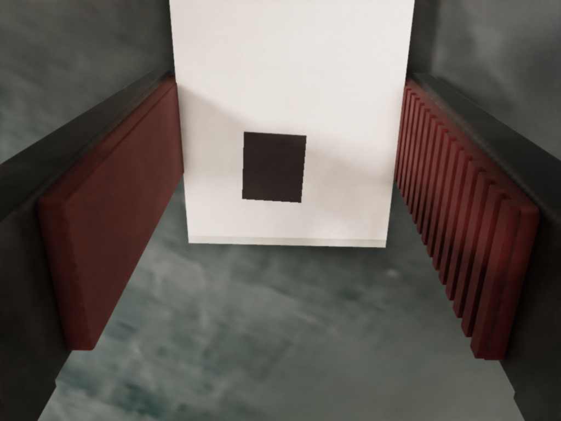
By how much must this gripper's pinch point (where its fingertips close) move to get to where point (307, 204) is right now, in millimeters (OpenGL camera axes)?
(4, -20, 0)

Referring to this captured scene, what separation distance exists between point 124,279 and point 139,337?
0.350 ft

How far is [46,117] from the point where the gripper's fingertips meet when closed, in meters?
0.069

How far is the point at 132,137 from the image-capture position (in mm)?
80

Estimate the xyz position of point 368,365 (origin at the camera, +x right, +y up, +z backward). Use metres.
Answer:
(0.031, -0.054, -0.180)

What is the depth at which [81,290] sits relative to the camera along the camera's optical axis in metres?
0.062

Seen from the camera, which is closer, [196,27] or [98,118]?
[98,118]

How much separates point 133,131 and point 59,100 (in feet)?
0.234

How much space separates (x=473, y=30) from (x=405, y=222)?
56 mm

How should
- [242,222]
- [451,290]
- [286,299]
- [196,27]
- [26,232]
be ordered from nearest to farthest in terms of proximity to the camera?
[26,232] < [451,290] < [196,27] < [242,222] < [286,299]

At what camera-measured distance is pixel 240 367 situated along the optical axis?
0.595ft

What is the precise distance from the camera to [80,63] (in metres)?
0.135

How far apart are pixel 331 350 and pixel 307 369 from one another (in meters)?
0.012

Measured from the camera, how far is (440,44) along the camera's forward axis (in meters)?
0.131

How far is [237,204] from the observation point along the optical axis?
0.124 metres

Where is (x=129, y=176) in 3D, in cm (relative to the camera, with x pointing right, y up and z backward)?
(-2.3, 0.5, -7.9)

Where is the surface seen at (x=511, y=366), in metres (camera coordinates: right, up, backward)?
(0.028, -0.019, -0.061)

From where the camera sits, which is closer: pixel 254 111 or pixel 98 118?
pixel 98 118

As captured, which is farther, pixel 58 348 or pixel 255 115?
pixel 255 115

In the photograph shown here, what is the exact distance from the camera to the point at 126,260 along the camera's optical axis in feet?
0.258

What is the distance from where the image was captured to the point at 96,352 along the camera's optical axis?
17.9 centimetres

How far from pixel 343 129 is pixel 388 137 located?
10mm

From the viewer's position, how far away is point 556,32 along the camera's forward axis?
13.0 centimetres

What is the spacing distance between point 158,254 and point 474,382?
4.70 inches

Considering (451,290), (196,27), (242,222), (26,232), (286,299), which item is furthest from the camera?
(286,299)

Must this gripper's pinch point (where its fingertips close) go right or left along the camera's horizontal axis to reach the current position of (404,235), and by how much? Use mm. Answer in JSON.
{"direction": "right", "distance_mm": 36}

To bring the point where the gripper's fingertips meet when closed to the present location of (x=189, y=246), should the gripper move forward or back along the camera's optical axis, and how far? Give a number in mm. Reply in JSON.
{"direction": "forward", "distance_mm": 37}
